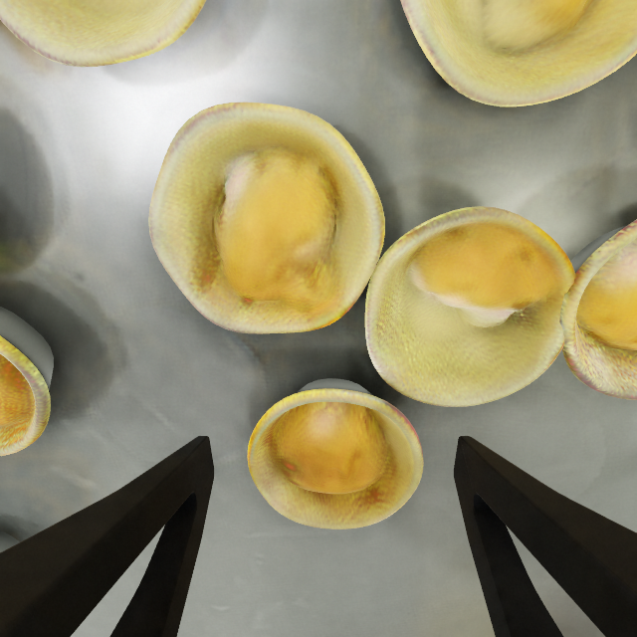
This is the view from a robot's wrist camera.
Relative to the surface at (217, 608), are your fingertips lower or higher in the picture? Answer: higher
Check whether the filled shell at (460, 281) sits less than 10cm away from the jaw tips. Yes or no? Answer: yes
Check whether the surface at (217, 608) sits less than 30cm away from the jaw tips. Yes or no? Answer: yes
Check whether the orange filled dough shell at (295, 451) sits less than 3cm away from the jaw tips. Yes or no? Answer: yes
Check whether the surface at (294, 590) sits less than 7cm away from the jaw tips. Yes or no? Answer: no
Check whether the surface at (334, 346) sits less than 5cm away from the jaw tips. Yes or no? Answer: yes
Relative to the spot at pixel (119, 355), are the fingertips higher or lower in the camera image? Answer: lower
